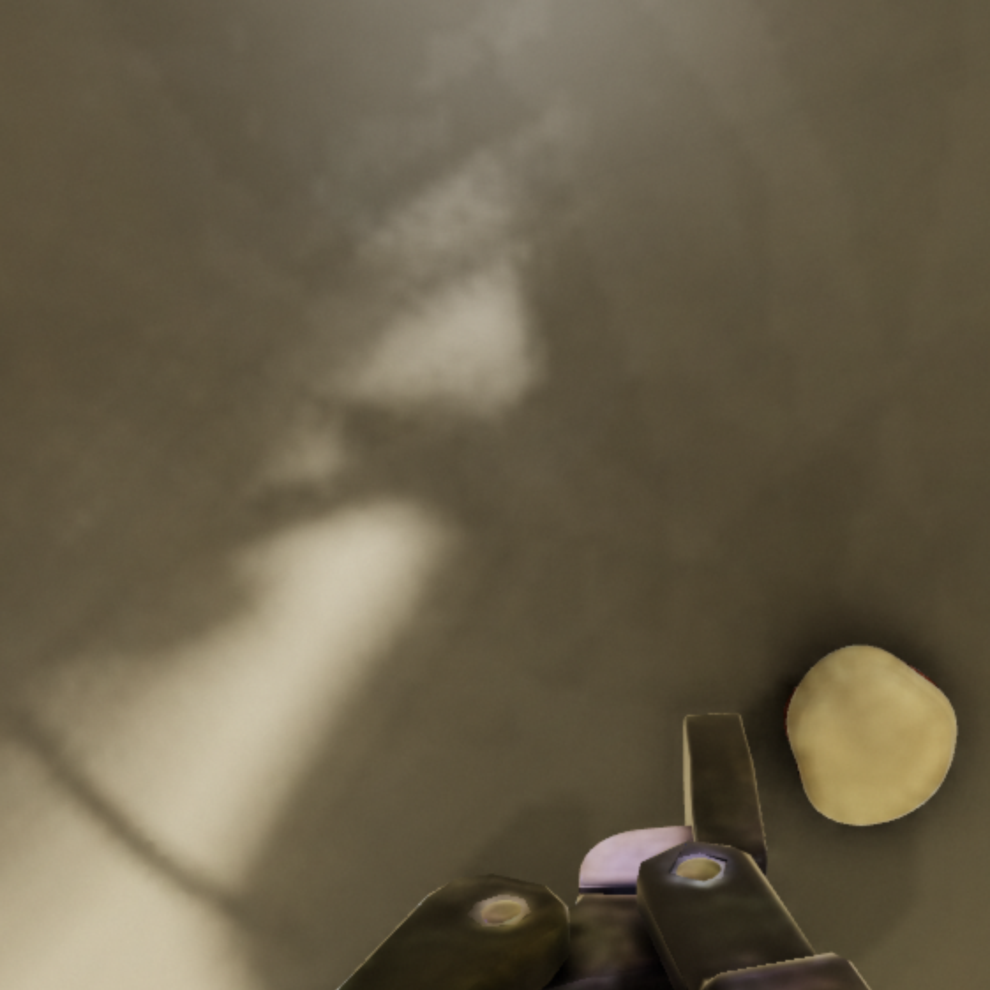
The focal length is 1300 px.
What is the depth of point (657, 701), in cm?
18.6
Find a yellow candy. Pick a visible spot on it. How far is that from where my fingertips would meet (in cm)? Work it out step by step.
Where the fingertips would meet: pixel (892, 778), depth ≈ 17.0 cm
Yellow candy: pixel (855, 720), depth ≈ 17.4 cm
Forward = object depth - fingertip depth = 17.4 - 17.0 = 0.4 cm
Right of the fingertips ≈ -0.4 cm
Down from the fingertips ≈ -0.7 cm
Total distance = √(forward² + right² + down²) = √(0.4² + (-0.4)² + (-0.7)²) = 0.9 cm
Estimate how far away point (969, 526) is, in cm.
17.7
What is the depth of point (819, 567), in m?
0.18
